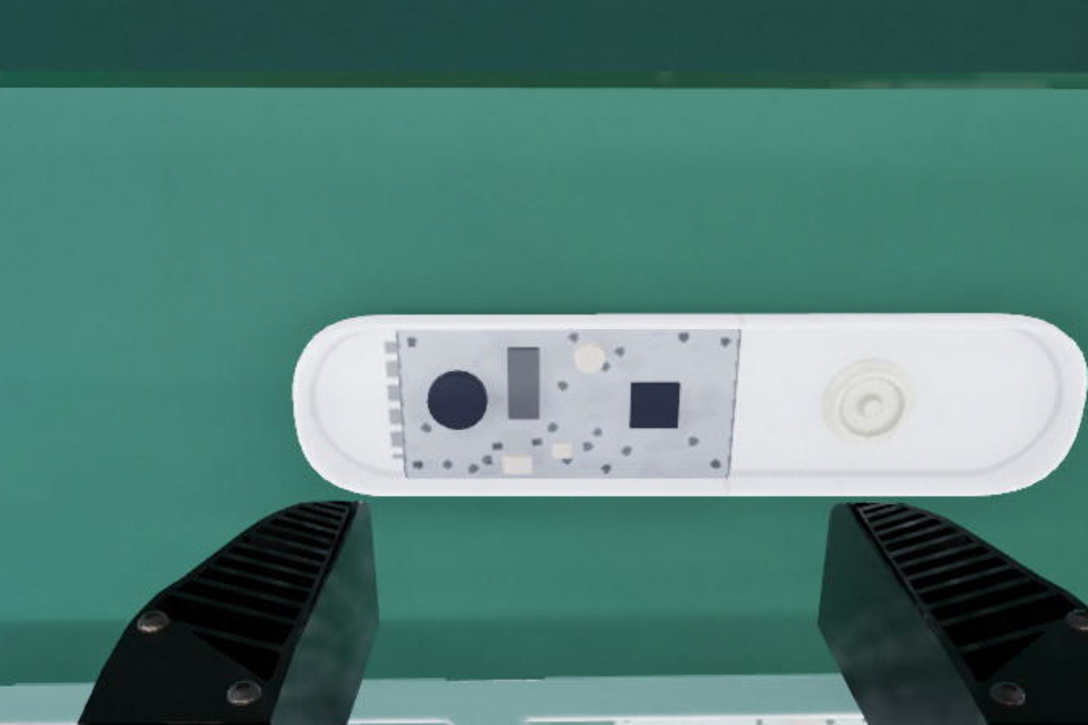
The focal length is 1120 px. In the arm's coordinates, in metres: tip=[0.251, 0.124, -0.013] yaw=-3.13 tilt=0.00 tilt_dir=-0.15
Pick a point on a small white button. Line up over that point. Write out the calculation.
Small white button: pixel (873, 416)
Spot straight below the gripper: (589, 453)
Offset right in the image: about 0.055 m
Offset up in the image: about 0.008 m
Image right, in the arm's axes = (cos(yaw), sin(yaw)) = (cos(-3.13), sin(-3.13)) = (-1.000, -0.012)
Image up, in the arm's axes = (-sin(yaw), cos(yaw)) = (0.012, -1.000)
Move = offset right * image right + offset up * image up = 0.055 * (-1.000, -0.012) + 0.008 * (0.012, -1.000) = (-0.055, -0.009) m
Goal = tip + move = (0.251, 0.124) + (-0.055, -0.009) = (0.196, 0.115) m
Length of the move = sqrt((-0.055)^2 + (-0.009)^2) = 0.056 m
Lined up to begin with (within 0.02 m)? 0.056 >= 0.02, so no
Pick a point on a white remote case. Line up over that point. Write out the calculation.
White remote case: pixel (1014, 385)
Spot straight below the gripper: (589, 453)
Offset right in the image: about 0.082 m
Offset up in the image: about 0.014 m
Image right, in the arm's axes = (cos(yaw), sin(yaw)) = (cos(-3.13), sin(-3.13)) = (-1.000, -0.012)
Image up, in the arm's axes = (-sin(yaw), cos(yaw)) = (0.012, -1.000)
Move = offset right * image right + offset up * image up = 0.082 * (-1.000, -0.012) + 0.014 * (0.012, -1.000) = (-0.082, -0.015) m
Goal = tip + move = (0.251, 0.124) + (-0.082, -0.015) = (0.169, 0.109) m
Length of the move = sqrt((-0.082)^2 + (-0.015)^2) = 0.083 m
Lined up to begin with (within 0.02 m)? 0.083 >= 0.02, so no
